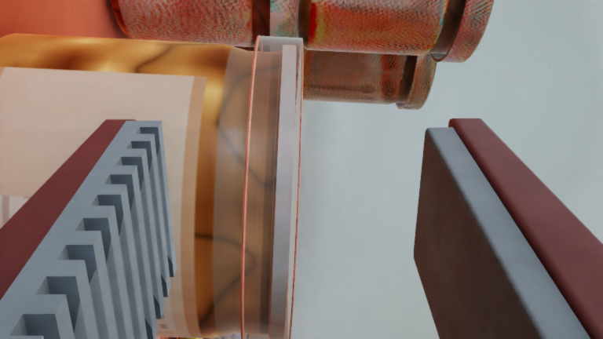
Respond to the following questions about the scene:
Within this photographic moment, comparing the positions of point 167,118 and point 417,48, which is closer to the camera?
point 167,118

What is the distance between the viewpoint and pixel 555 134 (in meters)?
0.668

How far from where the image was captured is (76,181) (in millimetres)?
55

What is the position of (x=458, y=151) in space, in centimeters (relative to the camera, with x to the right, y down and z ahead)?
(1.6, -0.2, 6.3)

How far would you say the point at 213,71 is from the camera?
0.475 feet

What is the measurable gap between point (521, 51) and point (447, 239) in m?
0.651

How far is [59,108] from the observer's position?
13.5cm

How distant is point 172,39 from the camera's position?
285 millimetres

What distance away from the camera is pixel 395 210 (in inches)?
26.45

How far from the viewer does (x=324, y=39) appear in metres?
0.278

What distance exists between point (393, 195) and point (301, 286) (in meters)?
0.144

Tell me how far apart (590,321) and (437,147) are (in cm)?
2.9

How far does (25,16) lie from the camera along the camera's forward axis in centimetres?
18.3

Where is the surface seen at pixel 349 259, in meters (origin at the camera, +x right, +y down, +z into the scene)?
(0.054, 0.100, 0.677)

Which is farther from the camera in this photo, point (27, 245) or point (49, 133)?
point (49, 133)

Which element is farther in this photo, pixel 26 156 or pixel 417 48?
pixel 417 48

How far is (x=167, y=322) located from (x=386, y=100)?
0.259 m

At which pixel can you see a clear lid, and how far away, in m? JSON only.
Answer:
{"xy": [271, 309], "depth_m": 0.139}
